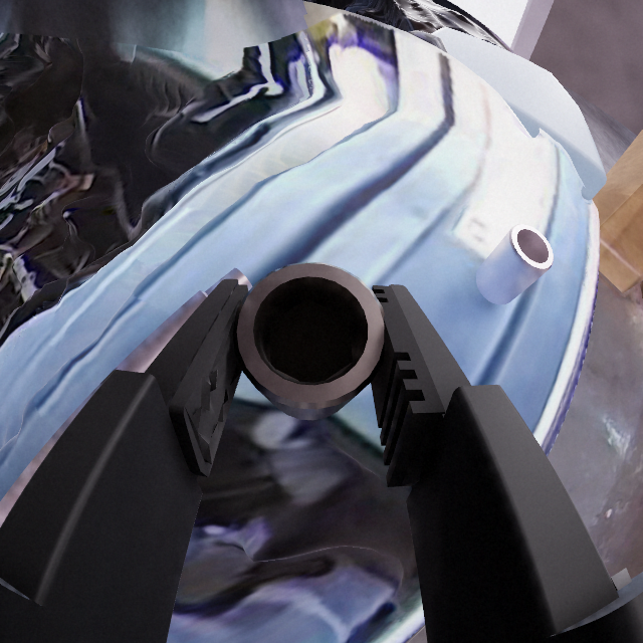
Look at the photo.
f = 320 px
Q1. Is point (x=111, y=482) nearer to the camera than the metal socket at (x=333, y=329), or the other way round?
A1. Point (x=111, y=482)

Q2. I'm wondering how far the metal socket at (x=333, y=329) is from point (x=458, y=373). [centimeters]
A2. 2.6 cm

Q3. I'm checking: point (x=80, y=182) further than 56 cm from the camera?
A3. No

